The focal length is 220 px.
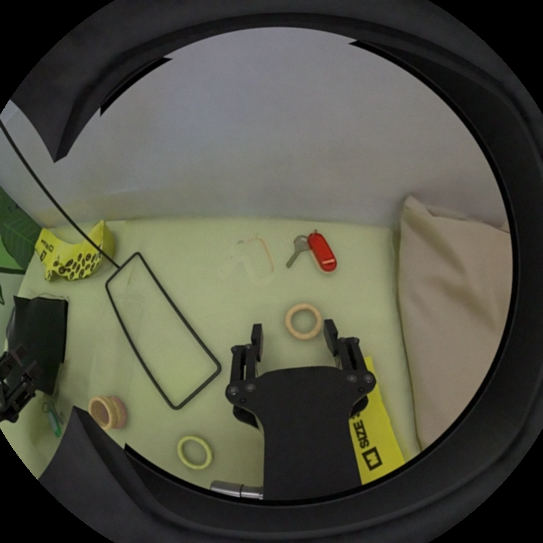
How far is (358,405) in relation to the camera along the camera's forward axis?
11.3cm

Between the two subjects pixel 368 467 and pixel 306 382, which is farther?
pixel 368 467

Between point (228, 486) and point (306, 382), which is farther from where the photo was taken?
point (306, 382)

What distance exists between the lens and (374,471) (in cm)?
13.2

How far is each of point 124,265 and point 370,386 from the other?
0.316m

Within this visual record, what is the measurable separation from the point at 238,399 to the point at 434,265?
0.782ft

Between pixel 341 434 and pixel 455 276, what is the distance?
0.219 m

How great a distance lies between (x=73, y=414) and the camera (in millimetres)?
8

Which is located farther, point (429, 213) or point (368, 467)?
point (429, 213)

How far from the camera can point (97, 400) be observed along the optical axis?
0.151 metres

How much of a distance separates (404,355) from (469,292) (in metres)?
0.109

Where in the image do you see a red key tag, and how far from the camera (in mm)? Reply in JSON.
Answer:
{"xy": [328, 259], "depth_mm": 245}

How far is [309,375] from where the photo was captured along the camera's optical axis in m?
0.119

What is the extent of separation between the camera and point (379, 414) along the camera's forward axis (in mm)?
161

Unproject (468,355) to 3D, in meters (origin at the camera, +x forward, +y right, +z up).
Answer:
(0.151, 0.213, -0.091)

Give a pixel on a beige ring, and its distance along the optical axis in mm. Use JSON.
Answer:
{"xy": [111, 422], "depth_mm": 141}

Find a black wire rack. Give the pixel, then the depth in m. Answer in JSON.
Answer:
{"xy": [218, 366], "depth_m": 0.196}

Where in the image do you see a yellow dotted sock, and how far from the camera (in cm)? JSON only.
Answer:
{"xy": [85, 255], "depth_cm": 26.2}

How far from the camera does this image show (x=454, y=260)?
0.189 m

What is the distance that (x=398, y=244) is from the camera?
0.223 metres

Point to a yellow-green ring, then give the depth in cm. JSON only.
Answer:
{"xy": [199, 439], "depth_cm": 15.9}

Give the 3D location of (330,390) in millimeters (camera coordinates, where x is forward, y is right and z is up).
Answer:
(106, 33, -67)
